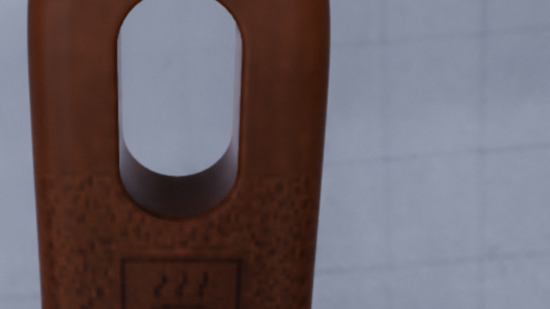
Question: Of the two, the surface at (172, 306) and the surface at (534, 20), which is closest to the camera?
Answer: The surface at (172, 306).

Question: Depth of the surface at (46, 243) from the viewer? Give it in cm.
Answer: About 9.0 cm.

Question: I'm checking: the surface at (283, 224) further than 20 cm from the camera? (yes/no)
Answer: no

Question: From where this photo was taken, how far away is the surface at (324, 216)? Give it in cm.
Answer: Somewhere near 21.3 cm.

Question: What distance is there between the surface at (534, 20) and the surface at (324, 216)? Give it in cm.
Answer: approx 5.6 cm

Question: The surface at (124, 29) is how far from the camera? Give it in cm.
Answer: Depth: 19.9 cm.

Question: What's the depth of the surface at (514, 215) in this frame? Give it in cm.
Answer: Looks like 21.8 cm.

Question: If I drew a straight line from the surface at (514, 215) to the surface at (172, 306), how long would it be? Give it in cm.
Answer: 13.8 cm

